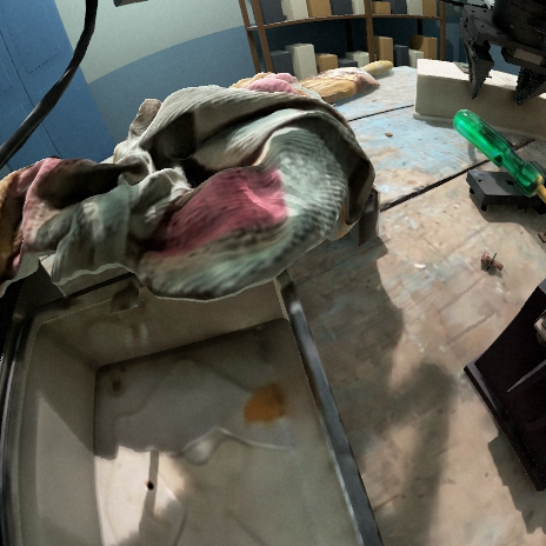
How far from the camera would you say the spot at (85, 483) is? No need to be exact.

10 centimetres

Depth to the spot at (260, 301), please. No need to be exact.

14 centimetres

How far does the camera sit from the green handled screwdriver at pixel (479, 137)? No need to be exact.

17 centimetres

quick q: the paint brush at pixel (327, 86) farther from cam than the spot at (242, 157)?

yes

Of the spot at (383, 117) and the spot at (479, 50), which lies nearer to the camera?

the spot at (479, 50)

